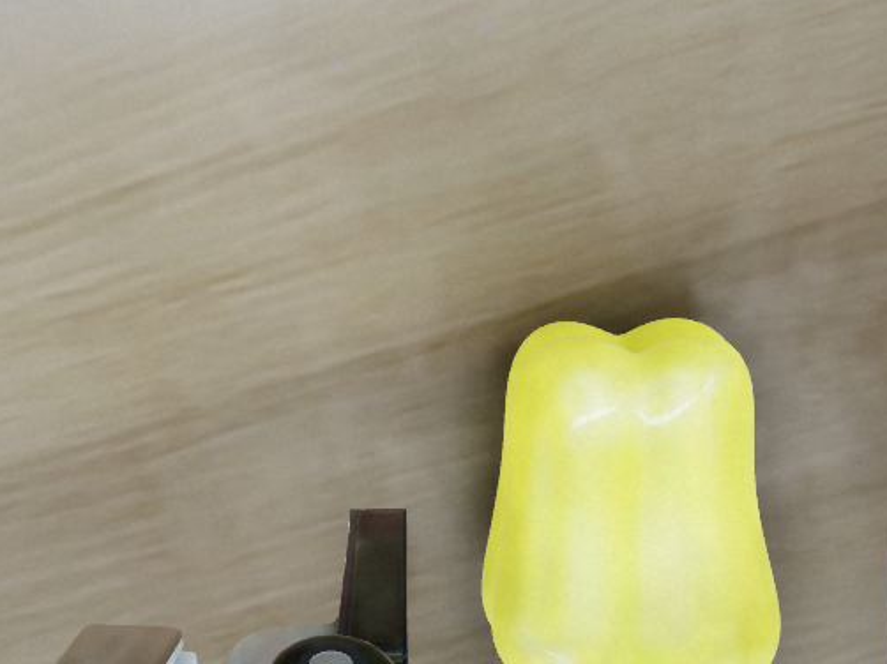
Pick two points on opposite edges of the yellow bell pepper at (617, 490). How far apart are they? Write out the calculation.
True span ~ 4.1 cm
Opposite edges: (496, 490), (755, 490)
Apparent span = 755 - 496 = 259 px
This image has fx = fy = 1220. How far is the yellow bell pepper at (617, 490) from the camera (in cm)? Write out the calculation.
Depth = focal length * true span / apparent span = 1220 * 4.1 / 259 = 19.3 cm
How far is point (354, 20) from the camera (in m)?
0.21
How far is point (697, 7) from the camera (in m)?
0.20
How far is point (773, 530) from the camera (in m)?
0.22
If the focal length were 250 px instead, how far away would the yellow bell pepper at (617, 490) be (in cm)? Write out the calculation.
Depth = focal length * true span / apparent span = 250 * 4.1 / 259 = 4.0 cm
